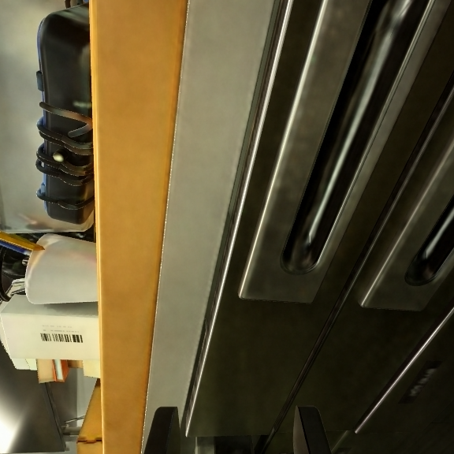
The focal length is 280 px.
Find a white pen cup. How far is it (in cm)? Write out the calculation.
Location: (53, 278)
Endpoints: (61, 235), (61, 302)
Span in the image = 302 - 235 = 67 px
True span ~ 7.1 cm
Depth = focal length * true span / span in the image = 280 * 7.1 / 67 = 29.7 cm
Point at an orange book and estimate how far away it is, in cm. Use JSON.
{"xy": [60, 365], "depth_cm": 52.8}
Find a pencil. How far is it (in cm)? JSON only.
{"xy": [33, 245], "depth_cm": 28.4}
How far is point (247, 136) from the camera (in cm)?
53.0
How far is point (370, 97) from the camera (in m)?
0.138
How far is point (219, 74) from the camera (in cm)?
12.6
